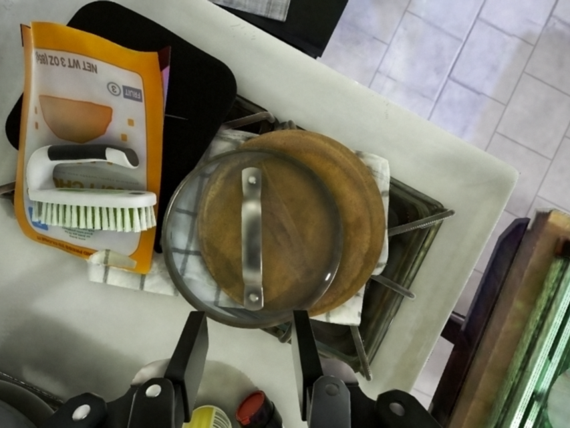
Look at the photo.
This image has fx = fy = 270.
[INFO] straight-line distance the glass lid seen at 282,243 to the stove burner grate seen at 442,217: 0.171m.
[INFO] the spot at 201,314 camera distance: 0.121m.
[INFO] 3D distance between the spot at 434,32 and the spot at 139,261: 1.584m.
[INFO] the stove burner grate seen at 442,217 distance from viewpoint: 0.292m.
